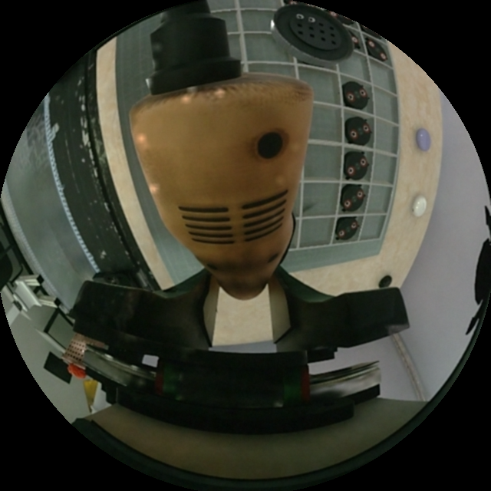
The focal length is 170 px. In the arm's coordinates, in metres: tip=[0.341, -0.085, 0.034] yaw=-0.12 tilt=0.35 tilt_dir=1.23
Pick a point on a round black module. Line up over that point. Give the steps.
Round black module: pixel (352, 159)
Going straight down, the gripper lands at: (239, 207)
Gap right in the picture ≈ 0.161 m
Gap up in the picture ≈ 0.084 m
Picture right, in the arm's axes = (cos(yaw), sin(yaw)) = (cos(-0.12), sin(-0.12)) = (0.993, -0.120)
Picture up, in the arm's axes = (-sin(yaw), cos(yaw)) = (0.120, 0.993)
Move = gap right × picture right + gap up × picture up = 0.161 × (0.993, -0.120) + 0.084 × (0.120, 0.993) = (0.170, 0.064) m
Target = tip + move = (0.341, -0.085) + (0.170, 0.064) = (0.511, -0.021) m
Length of the move = √(0.170² + 0.064²) = 0.182 m
Lined up before the move (within 0.02 m)? 0.182 ≥ 0.02, so no
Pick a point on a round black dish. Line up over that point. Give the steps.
Round black dish: pixel (315, 63)
Going straight down, the gripper lands at: (239, 207)
Gap right in the picture ≈ 0.092 m
Gap up in the picture ≈ 0.213 m
Picture right, in the arm's axes = (cos(yaw), sin(yaw)) = (cos(-0.12), sin(-0.12)) = (0.993, -0.120)
Picture up, in the arm's axes = (-sin(yaw), cos(yaw)) = (0.120, 0.993)
Move = gap right × picture right + gap up × picture up = 0.092 × (0.993, -0.120) + 0.213 × (0.120, 0.993) = (0.117, 0.200) m
Target = tip + move = (0.341, -0.085) + (0.117, 0.200) = (0.458, 0.115) m
Length of the move = √(0.117² + 0.200²) = 0.232 m
Lined up before the move (within 0.02 m)? 0.232 ≥ 0.02, so no
